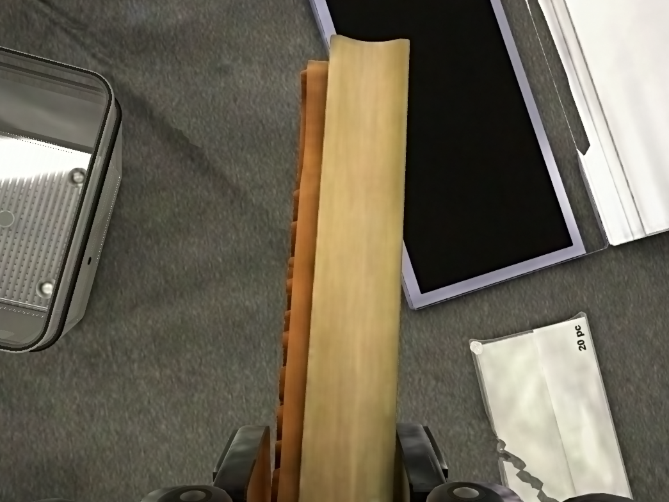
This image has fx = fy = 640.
the wooden block at x=310, y=479 distance to camera: 11.8 centimeters.
point x=360, y=400 depth from viewpoint: 12.4 centimeters.
sensor-to-point x=373, y=486 distance: 11.9 centimeters.
foreground pick, the clear holder at x=105, y=177 vs point x=248, y=205: The clear holder at x=105, y=177.
range to point x=298, y=438: 12.7 centimeters.
estimated 3D distance, the wooden block at x=310, y=479 to point x=668, y=473: 30.5 centimeters.
camera-to-point x=177, y=250 distance: 32.0 centimeters.
